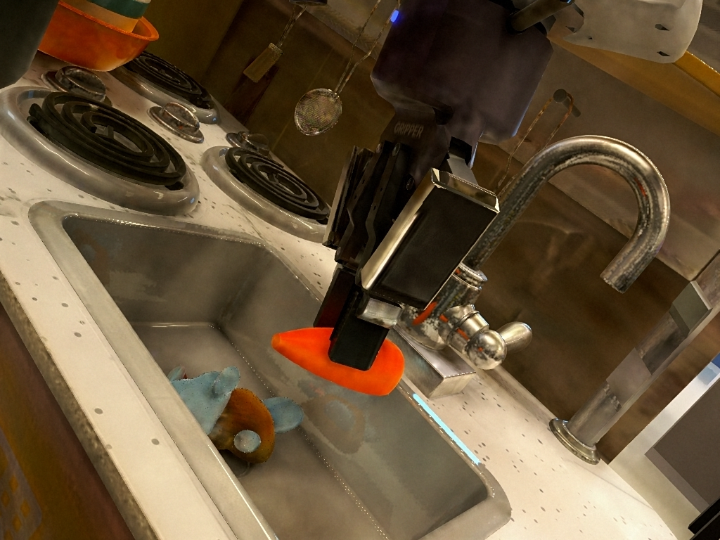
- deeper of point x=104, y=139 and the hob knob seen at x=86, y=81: the hob knob seen at x=86, y=81
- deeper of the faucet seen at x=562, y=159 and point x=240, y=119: point x=240, y=119
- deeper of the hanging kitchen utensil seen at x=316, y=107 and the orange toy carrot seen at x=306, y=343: the hanging kitchen utensil
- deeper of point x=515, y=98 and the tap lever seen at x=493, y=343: the tap lever seen at x=493, y=343
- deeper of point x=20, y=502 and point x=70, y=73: point x=70, y=73
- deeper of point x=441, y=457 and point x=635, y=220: point x=635, y=220
